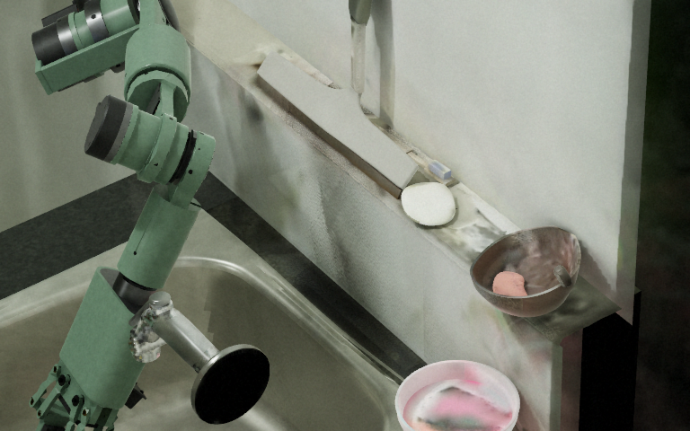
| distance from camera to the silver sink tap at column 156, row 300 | 1.86m |
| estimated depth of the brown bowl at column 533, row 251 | 2.11m |
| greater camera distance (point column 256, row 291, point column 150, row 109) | point column 256, row 291 |
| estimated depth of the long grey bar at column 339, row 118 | 2.28m |
